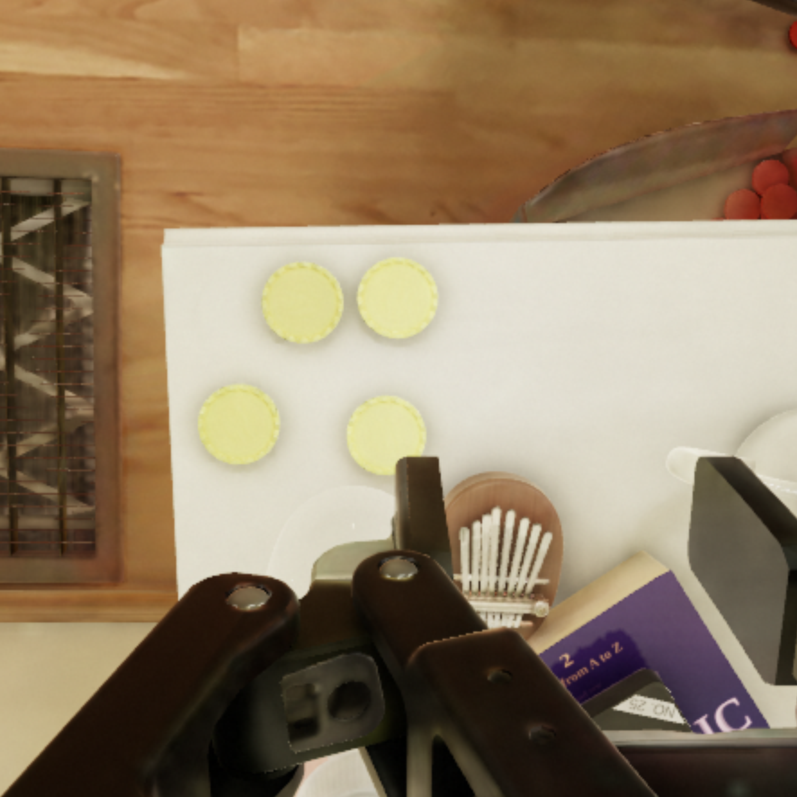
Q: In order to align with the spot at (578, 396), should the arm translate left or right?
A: From what I can see, right.
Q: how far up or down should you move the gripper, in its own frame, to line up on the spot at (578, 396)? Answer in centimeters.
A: Move the gripper 5.1 centimeters down.
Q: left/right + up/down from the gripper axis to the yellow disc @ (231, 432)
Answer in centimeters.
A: You'd move 9.2 centimeters left and 6.0 centimeters down.
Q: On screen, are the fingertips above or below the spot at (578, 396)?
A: The fingertips appear below the spot at (578, 396) in the image.
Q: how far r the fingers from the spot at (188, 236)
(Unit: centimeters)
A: About 25.0 centimeters from the spot at (188, 236).
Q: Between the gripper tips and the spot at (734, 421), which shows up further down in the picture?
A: In the picture, the gripper tips appear further down.
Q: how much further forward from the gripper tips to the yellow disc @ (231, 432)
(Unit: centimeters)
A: 19.8 centimeters.
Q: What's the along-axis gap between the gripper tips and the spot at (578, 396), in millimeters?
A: 209 millimeters or so.
